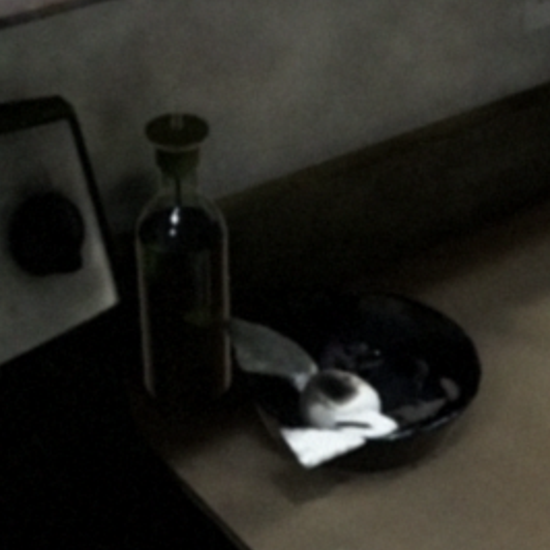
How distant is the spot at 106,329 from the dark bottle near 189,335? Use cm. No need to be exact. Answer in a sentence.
The real-world distance between the dark bottle near 189,335 and the spot at 106,329 is approximately 7 cm.
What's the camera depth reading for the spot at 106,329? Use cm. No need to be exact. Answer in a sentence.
The estimated depth of the spot at 106,329 from the camera is 109 cm.
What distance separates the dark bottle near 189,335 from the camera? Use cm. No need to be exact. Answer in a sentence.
Measured from the camera, the dark bottle near 189,335 is 113 cm away.
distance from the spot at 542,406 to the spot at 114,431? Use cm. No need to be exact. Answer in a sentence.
The spot at 114,431 lies at a distance from the spot at 542,406 of about 32 cm.
